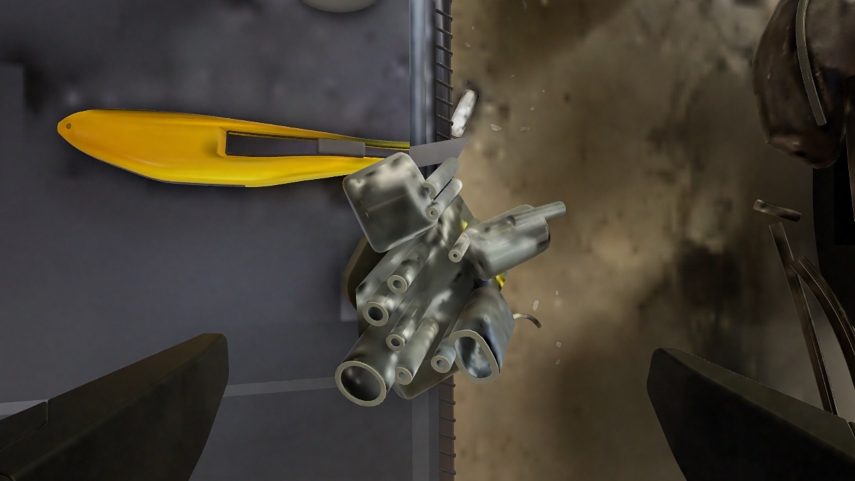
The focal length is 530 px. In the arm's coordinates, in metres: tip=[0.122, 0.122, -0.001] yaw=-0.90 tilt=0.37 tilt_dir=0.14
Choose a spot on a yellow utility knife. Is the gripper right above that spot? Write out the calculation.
Yellow utility knife: pixel (130, 133)
Where the gripper would land: (401, 331)
Gap right in the image: about -0.086 m
Gap up in the image: about 0.058 m
Image right, in the arm's axes = (cos(yaw), sin(yaw)) = (cos(-0.90), sin(-0.90)) = (0.622, -0.783)
Image up, in the arm's axes = (-sin(yaw), cos(yaw)) = (0.783, 0.622)
Move = gap right * image right + gap up * image up = -0.086 * (0.622, -0.783) + 0.058 * (0.783, 0.622) = (-0.008, 0.103) m
New position = tip + move = (0.122, 0.122) + (-0.008, 0.103) = (0.114, 0.225) m
Distance to move = sqrt((-0.008)^2 + 0.103^2) = 0.103 m
Lined up (within 0.02 m)? 0.103 >= 0.02, so no
